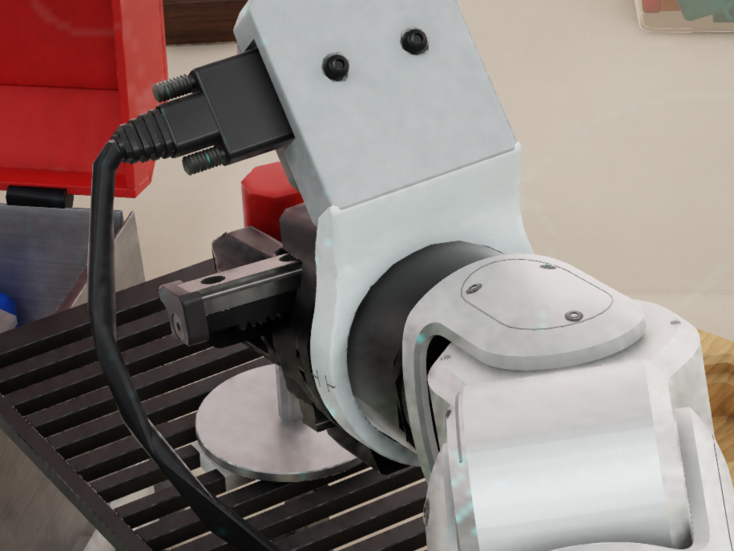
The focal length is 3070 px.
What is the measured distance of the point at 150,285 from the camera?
34.64 inches

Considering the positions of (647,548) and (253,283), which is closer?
(647,548)

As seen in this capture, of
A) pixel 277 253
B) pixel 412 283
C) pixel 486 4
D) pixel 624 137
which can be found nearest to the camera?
pixel 412 283

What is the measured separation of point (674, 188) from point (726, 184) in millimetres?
19

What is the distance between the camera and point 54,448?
2.668 feet

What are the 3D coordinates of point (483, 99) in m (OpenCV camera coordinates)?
(0.026, -0.040, 0.693)

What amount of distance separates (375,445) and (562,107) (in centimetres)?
52.4

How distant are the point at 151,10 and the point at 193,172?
29.4 centimetres

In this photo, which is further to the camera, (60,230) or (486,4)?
(486,4)

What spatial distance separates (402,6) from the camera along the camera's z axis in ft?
2.275

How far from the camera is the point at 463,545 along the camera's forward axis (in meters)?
0.575

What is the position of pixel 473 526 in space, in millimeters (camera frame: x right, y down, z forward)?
(20, 47, 572)

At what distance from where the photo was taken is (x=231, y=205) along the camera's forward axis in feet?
3.833

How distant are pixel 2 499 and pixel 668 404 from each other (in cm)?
33.9

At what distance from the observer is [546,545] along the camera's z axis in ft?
1.871

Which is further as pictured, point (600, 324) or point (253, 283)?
point (253, 283)

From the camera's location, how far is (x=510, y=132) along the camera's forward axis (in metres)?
0.693

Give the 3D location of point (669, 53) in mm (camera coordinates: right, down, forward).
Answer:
(122, -90, 1238)

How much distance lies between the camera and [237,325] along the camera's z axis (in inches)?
28.03

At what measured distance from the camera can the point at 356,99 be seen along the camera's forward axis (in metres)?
0.684

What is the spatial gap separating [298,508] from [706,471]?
0.731ft

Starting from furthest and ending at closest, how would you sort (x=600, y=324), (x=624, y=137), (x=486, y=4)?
(x=486, y=4) → (x=624, y=137) → (x=600, y=324)

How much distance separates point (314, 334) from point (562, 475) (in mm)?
138
